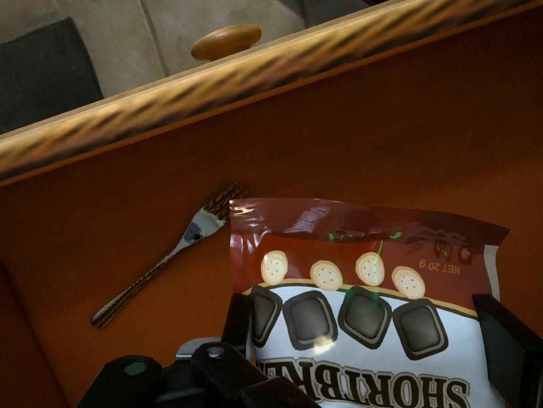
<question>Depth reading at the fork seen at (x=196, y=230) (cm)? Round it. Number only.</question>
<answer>36</answer>
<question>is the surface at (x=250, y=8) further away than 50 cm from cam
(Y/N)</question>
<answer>Y</answer>
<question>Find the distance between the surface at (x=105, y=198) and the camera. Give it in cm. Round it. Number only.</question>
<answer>36</answer>
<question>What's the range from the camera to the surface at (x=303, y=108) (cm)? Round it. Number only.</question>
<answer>35</answer>
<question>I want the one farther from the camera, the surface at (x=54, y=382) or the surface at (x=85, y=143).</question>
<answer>surface at (x=54, y=382)</answer>
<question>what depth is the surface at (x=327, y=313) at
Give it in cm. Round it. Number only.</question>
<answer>14</answer>
